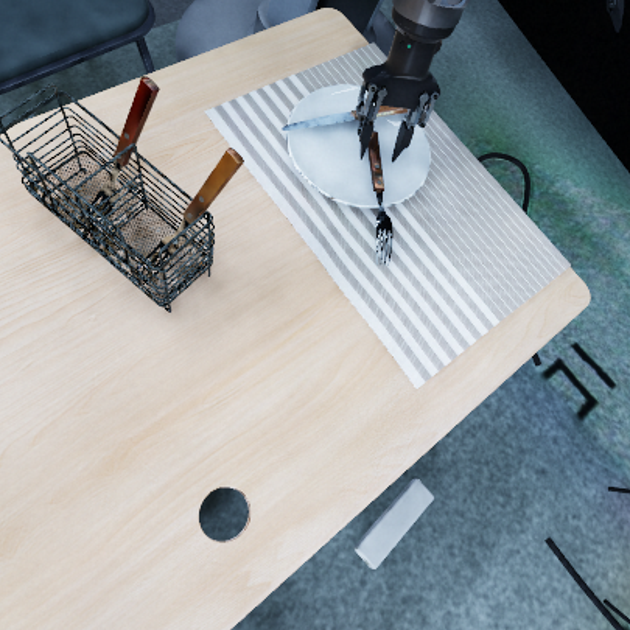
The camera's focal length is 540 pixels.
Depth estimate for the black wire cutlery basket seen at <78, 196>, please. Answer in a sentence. The camera sees the black wire cutlery basket seen at <78, 196> at a depth of 47.5 centimeters.
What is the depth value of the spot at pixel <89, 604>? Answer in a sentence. From the lens, the spot at pixel <89, 604> is about 51.2 centimeters away.
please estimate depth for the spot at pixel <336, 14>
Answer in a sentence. The z-distance from the camera to the spot at pixel <336, 14> is 81.8 centimeters.
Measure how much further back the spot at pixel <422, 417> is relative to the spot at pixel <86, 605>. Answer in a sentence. The spot at pixel <422, 417> sits deeper in the scene than the spot at pixel <86, 605>, by 11.7 centimeters.
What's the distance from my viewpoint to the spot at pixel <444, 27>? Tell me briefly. The depth of the spot at pixel <444, 27> is 52.9 centimeters.
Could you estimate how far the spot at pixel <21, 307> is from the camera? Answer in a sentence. Along the camera's viewing axis, the spot at pixel <21, 307> is 58.4 centimeters out.
